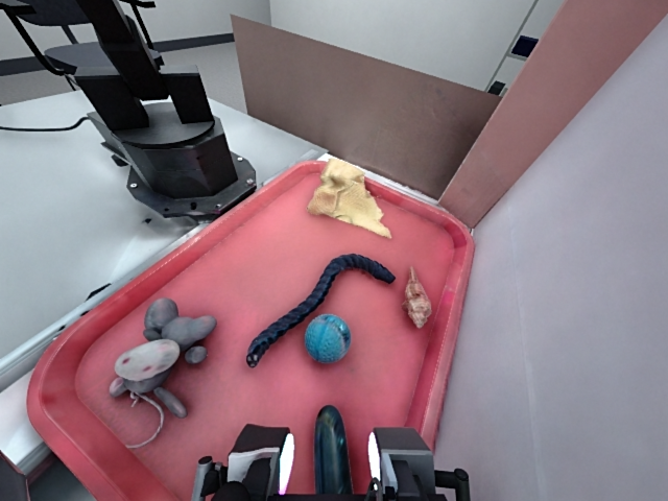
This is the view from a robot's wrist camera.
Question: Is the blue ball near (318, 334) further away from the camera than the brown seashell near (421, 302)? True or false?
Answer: False

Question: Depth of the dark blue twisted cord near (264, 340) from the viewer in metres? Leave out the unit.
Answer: 0.19

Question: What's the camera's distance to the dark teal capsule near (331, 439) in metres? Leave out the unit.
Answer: 0.15

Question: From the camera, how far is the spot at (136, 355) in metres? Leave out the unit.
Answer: 0.16

